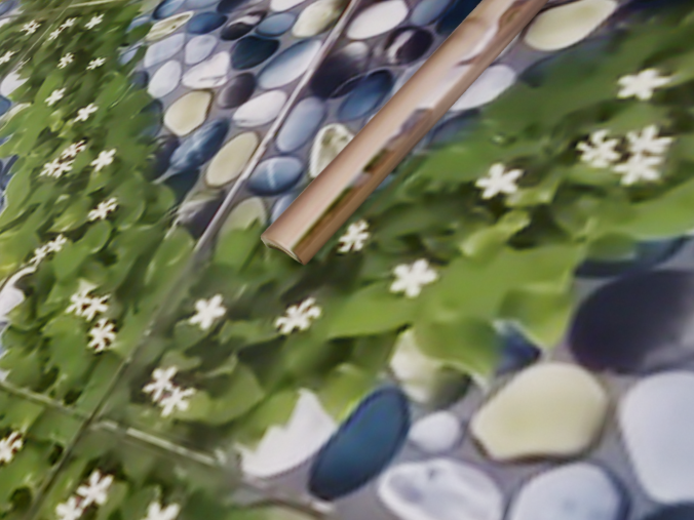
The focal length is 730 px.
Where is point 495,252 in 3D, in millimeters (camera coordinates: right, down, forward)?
(70, -3, 350)

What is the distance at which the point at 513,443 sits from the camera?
28.7 centimetres

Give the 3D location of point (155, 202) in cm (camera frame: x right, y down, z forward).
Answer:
(-13.0, -3.9, 48.8)

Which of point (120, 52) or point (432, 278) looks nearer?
point (432, 278)

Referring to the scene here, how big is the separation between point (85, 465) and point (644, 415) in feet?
0.870

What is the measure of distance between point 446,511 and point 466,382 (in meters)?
0.057

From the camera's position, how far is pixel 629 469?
265mm

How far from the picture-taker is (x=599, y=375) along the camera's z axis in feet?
0.958

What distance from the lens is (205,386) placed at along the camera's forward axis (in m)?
0.367

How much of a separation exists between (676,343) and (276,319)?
0.186m

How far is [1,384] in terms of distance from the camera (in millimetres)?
432

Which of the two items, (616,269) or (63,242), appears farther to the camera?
(63,242)

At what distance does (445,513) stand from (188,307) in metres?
0.196

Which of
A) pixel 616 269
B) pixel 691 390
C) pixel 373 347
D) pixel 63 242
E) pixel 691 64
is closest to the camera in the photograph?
pixel 691 390

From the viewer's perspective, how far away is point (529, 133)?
1.283 feet

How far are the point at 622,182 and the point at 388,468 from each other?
0.563 ft

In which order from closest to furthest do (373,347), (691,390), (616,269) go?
(691,390)
(616,269)
(373,347)

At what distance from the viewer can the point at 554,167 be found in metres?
0.369

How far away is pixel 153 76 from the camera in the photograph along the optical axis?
604 mm

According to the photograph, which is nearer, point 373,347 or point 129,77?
point 373,347

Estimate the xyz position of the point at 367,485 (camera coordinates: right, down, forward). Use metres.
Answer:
(0.008, 0.094, 0.299)

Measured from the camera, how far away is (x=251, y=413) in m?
0.345

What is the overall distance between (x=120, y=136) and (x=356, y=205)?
252 mm
